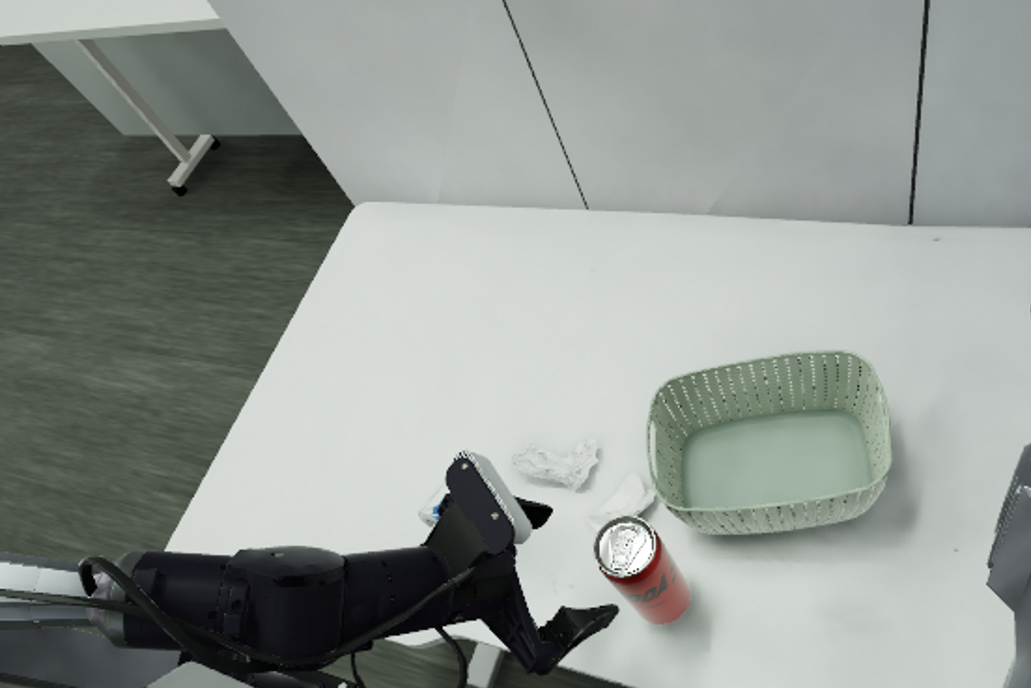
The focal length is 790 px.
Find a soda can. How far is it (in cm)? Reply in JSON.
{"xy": [667, 601], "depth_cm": 70.5}
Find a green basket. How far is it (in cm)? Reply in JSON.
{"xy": [781, 470], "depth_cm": 79.4}
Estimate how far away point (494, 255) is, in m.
1.061
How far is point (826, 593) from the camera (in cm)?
72.9
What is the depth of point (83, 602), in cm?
43.0
